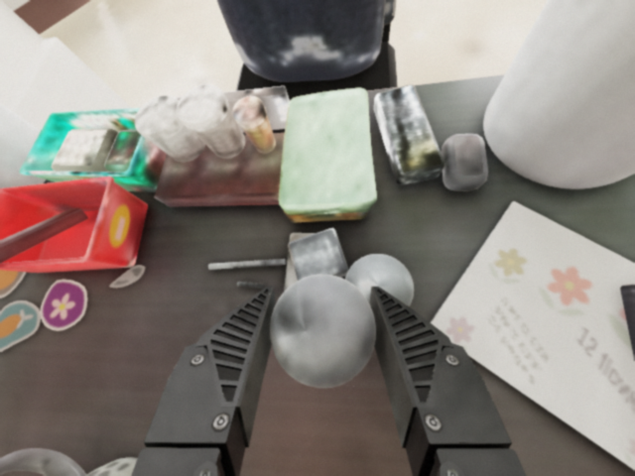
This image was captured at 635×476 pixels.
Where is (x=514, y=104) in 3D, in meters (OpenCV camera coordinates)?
(0.173, -0.117, 0.206)

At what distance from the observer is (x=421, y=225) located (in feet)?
0.788

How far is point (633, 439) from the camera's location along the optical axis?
164 mm

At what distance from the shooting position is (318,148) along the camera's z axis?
237mm

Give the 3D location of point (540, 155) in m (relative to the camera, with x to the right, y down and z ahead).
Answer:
(0.197, -0.073, 0.207)

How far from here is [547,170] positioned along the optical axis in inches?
8.42

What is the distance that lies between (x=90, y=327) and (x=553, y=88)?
0.478m

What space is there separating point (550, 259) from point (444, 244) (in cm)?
8.5

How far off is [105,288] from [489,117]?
1.515ft

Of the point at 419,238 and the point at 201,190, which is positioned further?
the point at 201,190

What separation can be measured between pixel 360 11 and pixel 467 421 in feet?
2.205

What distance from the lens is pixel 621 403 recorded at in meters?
0.171

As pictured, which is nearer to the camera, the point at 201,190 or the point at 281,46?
the point at 201,190

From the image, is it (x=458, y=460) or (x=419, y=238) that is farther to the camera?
(x=419, y=238)

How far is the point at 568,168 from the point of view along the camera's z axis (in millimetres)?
202

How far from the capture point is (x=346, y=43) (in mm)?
533

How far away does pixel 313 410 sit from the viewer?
0.204 m
